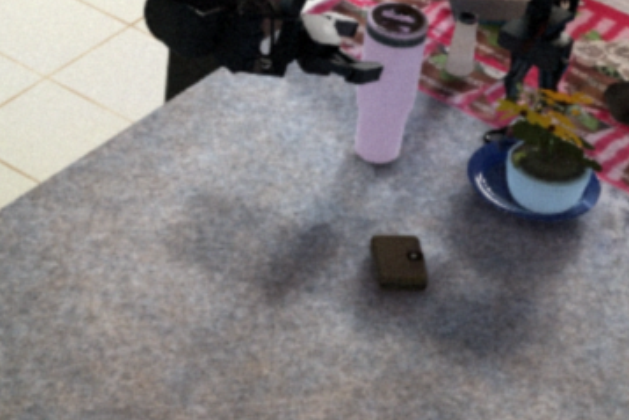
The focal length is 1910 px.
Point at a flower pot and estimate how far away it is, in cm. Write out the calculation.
Location: (540, 188)
Edge pixels: (507, 152), (585, 140)
Size in pixels = sqrt((585 - 507)^2 + (152 - 140)^2) = 79 px
Real size ≈ 11.9 cm
Depth = focal length * real size / size in pixels = 1910 * 11.9 / 79 = 287.7 cm
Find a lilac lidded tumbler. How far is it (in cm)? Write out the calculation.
Location: (380, 118)
Edge pixels: (356, 89), (414, 97)
Size in pixels = sqrt((414 - 356)^2 + (97 - 89)^2) = 59 px
Real size ≈ 8.5 cm
Depth = focal length * real size / size in pixels = 1910 * 8.5 / 59 = 275.2 cm
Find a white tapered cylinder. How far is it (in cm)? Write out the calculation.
Location: (468, 36)
Edge pixels: (457, 77), (465, 10)
Size in pixels = sqrt((465 - 457)^2 + (77 - 10)^2) = 67 px
Real size ≈ 10.9 cm
Depth = focal length * real size / size in pixels = 1910 * 10.9 / 67 = 310.7 cm
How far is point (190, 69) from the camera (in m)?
3.276
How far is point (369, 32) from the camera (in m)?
2.740
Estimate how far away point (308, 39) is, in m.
2.696
